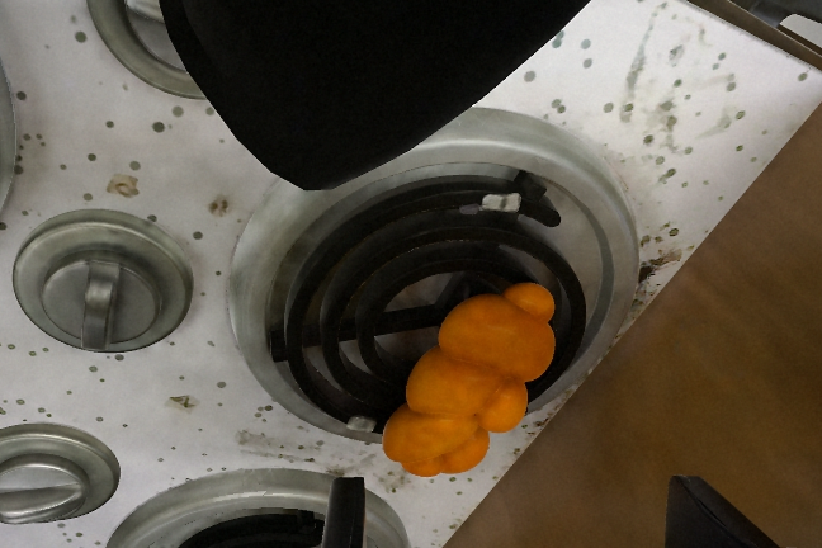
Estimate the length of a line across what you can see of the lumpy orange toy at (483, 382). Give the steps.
True size: about 3.5 cm
Edges: (424, 353), (526, 404)
Size in the image = sqrt((526 - 424)^2 + (404 - 353)^2) = 114 px
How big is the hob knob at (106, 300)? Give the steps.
True size: about 3.5 cm
Edges: (57, 262), (147, 332)
Size in the image = sqrt((147 - 57)^2 + (332 - 262)^2) = 114 px
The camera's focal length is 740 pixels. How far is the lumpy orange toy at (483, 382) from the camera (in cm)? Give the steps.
Depth = focal length * true size / size in the image = 740 * 3.5 / 114 = 22.7 cm
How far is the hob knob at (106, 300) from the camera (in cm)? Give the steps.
Depth = focal length * true size / size in the image = 740 * 3.5 / 114 = 22.7 cm
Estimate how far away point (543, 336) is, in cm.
21.7
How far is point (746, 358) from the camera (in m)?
0.220
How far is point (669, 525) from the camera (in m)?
0.154
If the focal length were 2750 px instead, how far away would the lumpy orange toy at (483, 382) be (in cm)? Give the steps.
Depth = focal length * true size / size in the image = 2750 * 3.5 / 114 = 84.4 cm
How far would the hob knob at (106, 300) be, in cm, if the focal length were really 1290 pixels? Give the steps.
Depth = focal length * true size / size in the image = 1290 * 3.5 / 114 = 39.6 cm
